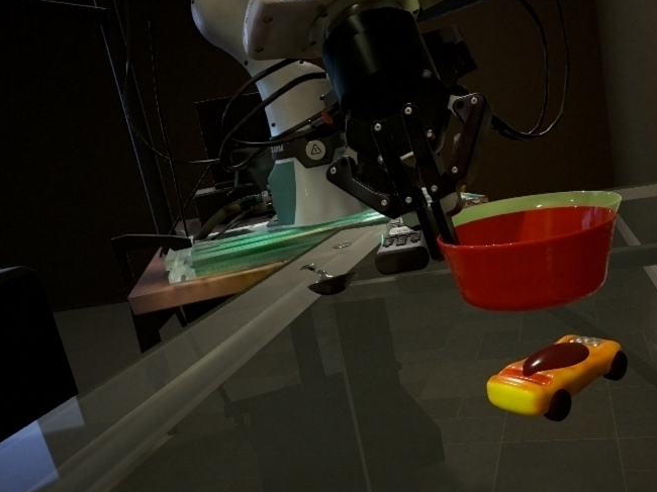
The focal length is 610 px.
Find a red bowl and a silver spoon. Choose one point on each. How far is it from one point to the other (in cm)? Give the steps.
Red bowl: pixel (518, 262), depth ≈ 36.6 cm
Silver spoon: pixel (317, 287), depth ≈ 50.2 cm
Gap in the image plane ≈ 13.5 cm
Depth gap = 50.2 - 36.6 = 13.6 cm
Straight-line distance = √(gap in the image plane² + depth gap²) = √(13.5² + 13.6²) = 19.2 cm
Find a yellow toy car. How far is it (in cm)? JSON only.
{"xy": [566, 359], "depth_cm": 25.8}
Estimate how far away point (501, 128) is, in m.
0.581
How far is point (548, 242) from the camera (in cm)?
35.9
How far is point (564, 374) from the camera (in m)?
0.249
